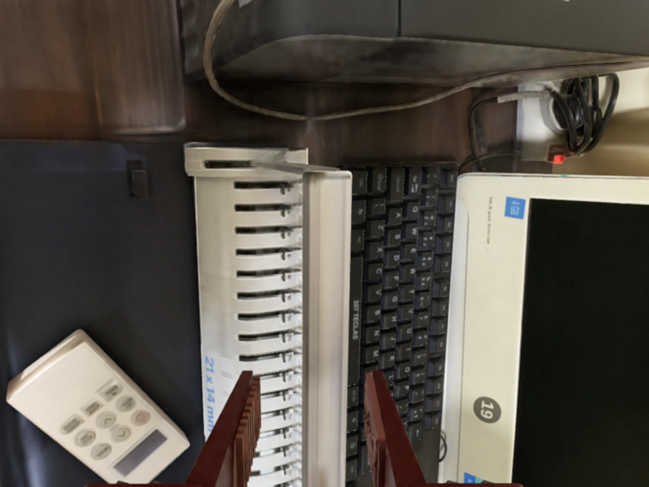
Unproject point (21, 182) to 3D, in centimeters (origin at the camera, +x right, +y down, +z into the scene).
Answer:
(-17.5, -3.5, 28.8)

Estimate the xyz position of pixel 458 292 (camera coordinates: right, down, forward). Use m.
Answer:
(0.131, 0.047, 0.486)

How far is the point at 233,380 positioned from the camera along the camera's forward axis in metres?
0.337

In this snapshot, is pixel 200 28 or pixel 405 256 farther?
pixel 405 256

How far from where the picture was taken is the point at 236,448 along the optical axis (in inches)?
5.62

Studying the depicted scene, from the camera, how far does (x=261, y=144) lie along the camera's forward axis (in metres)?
0.357

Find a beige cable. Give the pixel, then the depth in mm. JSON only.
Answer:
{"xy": [208, 64], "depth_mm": 272}

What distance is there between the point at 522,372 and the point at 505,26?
316mm

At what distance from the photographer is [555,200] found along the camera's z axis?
41.3cm

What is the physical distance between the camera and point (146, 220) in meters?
0.326

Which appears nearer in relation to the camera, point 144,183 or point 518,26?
point 518,26

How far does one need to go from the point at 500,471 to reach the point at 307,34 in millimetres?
449

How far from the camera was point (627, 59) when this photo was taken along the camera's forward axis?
13.06 inches

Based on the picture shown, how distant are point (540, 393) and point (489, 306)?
0.286 ft

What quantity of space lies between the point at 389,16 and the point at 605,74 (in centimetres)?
36.2

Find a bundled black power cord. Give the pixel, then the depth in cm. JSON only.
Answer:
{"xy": [575, 106], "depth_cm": 46.9}

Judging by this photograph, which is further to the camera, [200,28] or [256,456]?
[256,456]

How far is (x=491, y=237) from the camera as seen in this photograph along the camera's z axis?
0.455m

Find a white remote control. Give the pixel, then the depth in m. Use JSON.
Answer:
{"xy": [106, 422], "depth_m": 0.314}

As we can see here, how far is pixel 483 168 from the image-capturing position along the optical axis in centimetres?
49.5
